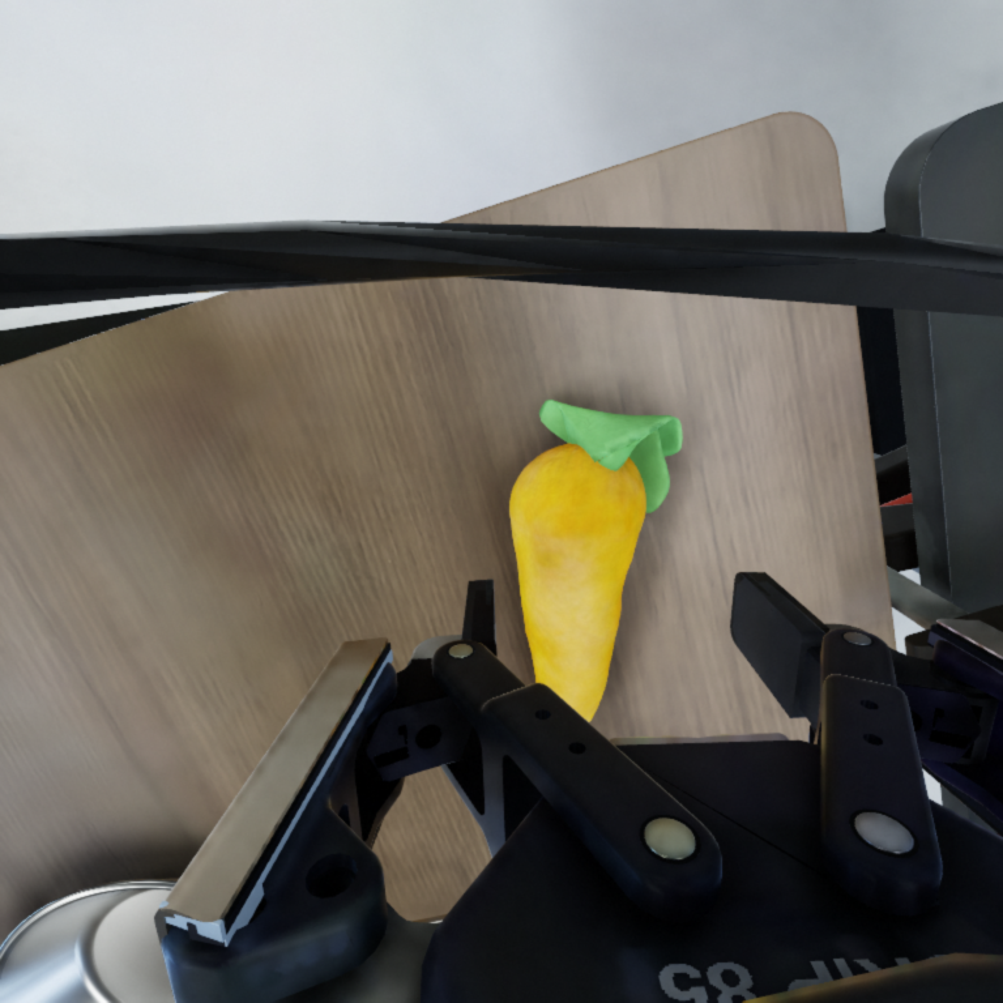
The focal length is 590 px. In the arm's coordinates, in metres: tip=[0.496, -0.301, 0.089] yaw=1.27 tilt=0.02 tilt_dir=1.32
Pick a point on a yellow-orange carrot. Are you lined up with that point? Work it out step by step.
Yellow-orange carrot: at (579, 604)
Going straight down, the gripper lands at: (603, 583)
Offset right in the picture ≈ -0.007 m
Offset up in the picture ≈ -0.006 m
Picture right, in the arm's axes = (cos(yaw), sin(yaw)) = (cos(1.27), sin(1.27)) = (0.296, 0.955)
Picture up, in the arm's axes = (-sin(yaw), cos(yaw)) = (-0.955, 0.296)
Move = offset right × picture right + offset up × picture up = -0.007 × (0.296, 0.955) + (-0.006) × (-0.955, 0.296) = (0.004, -0.008) m
Target = tip + move = (0.496, -0.301) + (0.004, -0.008) = (0.500, -0.309) m
Distance to move = √(0.004² + (-0.008)²) = 0.009 m
Lined up (within 0.02 m)? 0.009 < 0.02, so yes
